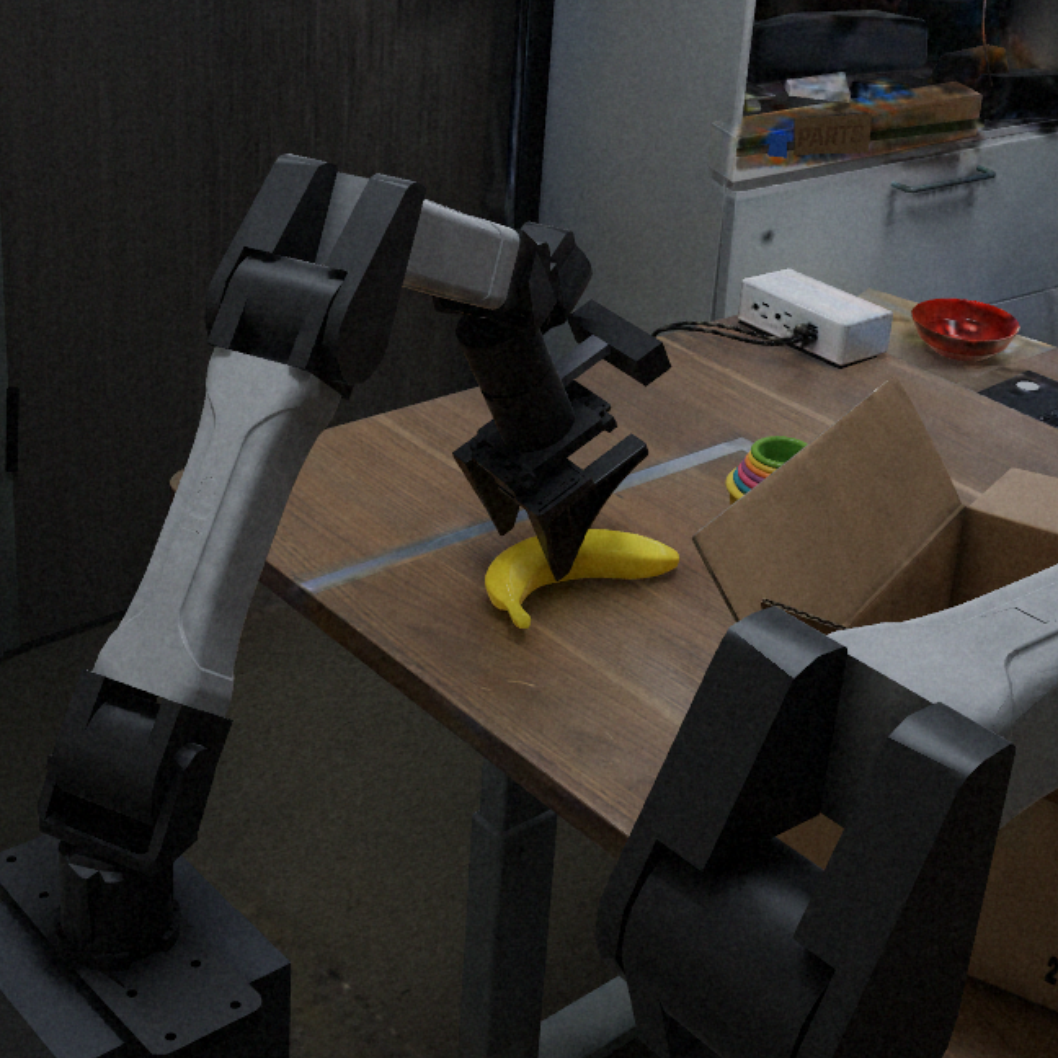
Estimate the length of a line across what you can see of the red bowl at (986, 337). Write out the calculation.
Real size ≈ 14.1 cm
Edges: (915, 329), (1018, 329)
Apparent size = 1018 - 915 = 103 px
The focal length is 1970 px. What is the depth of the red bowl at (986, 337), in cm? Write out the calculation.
Distance = focal length · real size / apparent size = 1970 · 14.1 / 103 = 269.7 cm
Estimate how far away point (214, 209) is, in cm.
293.7
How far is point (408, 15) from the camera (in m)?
3.049
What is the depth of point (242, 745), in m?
2.808
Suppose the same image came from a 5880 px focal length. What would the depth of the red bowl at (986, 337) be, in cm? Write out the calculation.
Distance = focal length · real size / apparent size = 5880 · 14.1 / 103 = 804.9 cm
